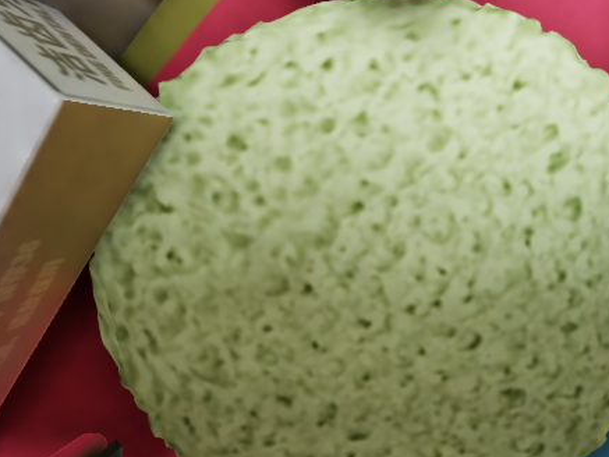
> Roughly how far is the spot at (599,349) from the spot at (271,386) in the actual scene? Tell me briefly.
Estimated: 4.7 centimetres.
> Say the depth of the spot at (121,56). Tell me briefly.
About 6.5 centimetres from the camera.
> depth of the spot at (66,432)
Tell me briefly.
Approximately 8.3 centimetres.
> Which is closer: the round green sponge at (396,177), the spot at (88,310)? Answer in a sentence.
Pretty sure it's the round green sponge at (396,177).
